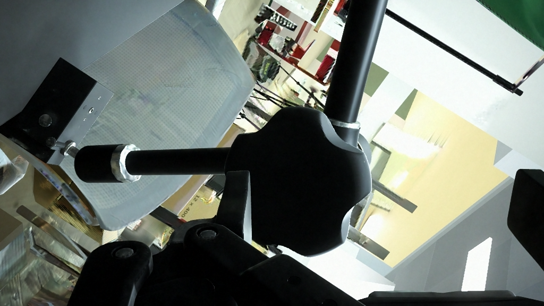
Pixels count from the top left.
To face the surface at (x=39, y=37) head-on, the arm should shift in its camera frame up.
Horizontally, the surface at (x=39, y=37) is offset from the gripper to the left.
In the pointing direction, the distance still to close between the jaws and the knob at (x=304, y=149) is 1.9 in.
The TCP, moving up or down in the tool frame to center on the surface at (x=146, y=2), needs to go 1.4 in up.
